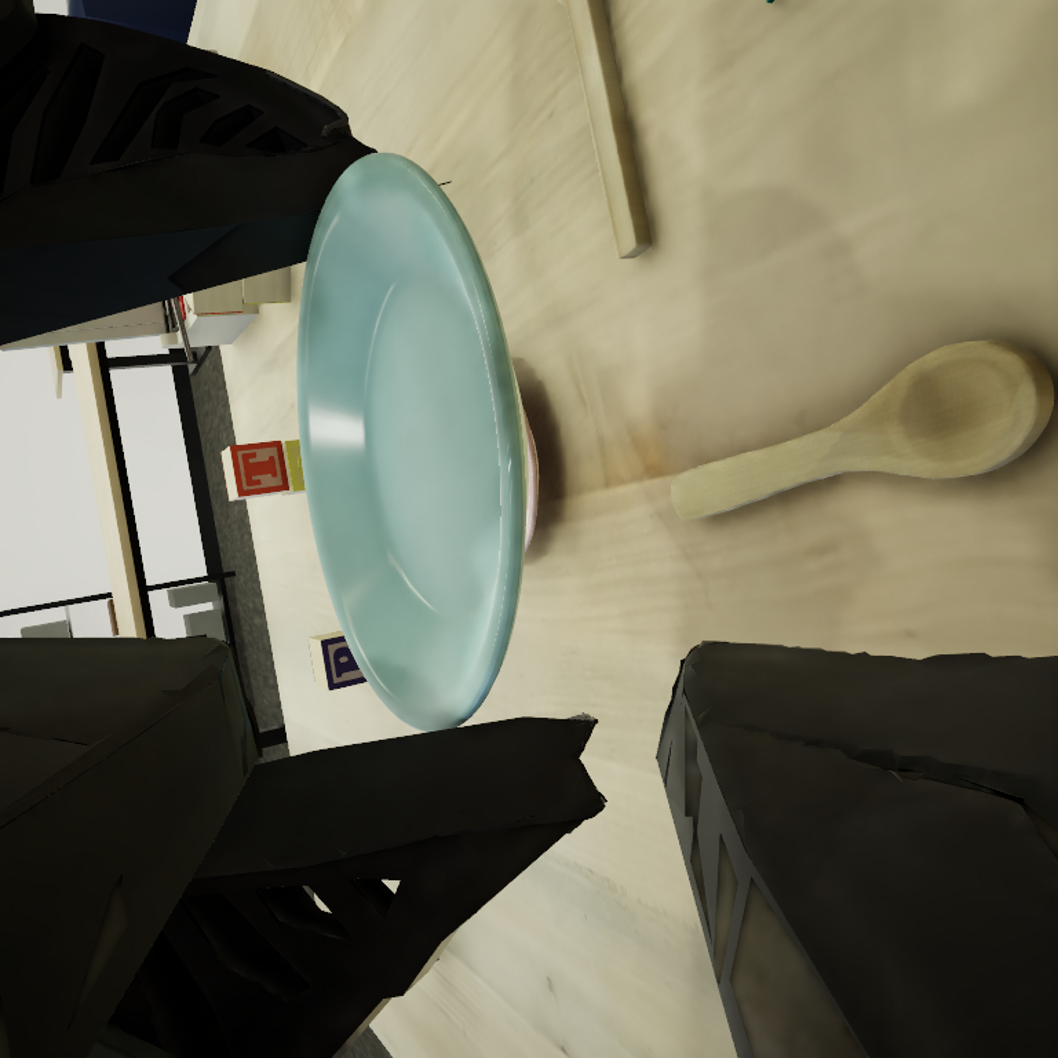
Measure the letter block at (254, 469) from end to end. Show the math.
Real span ≈ 3.7 cm
Opposite edges: (224, 474), (285, 465)
Span in pixels = sqrt((285 - 224)^2 + (474 - 465)^2) = 62 px
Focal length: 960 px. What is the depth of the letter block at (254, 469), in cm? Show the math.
Distance from the camera = focal length * real span / span in pixels = 960 * 3.7 / 62 = 57.3 cm
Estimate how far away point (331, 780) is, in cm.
11.5
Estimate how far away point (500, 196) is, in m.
0.33
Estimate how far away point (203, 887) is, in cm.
10.6
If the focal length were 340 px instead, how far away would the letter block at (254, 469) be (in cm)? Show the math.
Distance from the camera = focal length * real span / span in pixels = 340 * 3.7 / 62 = 20.3 cm
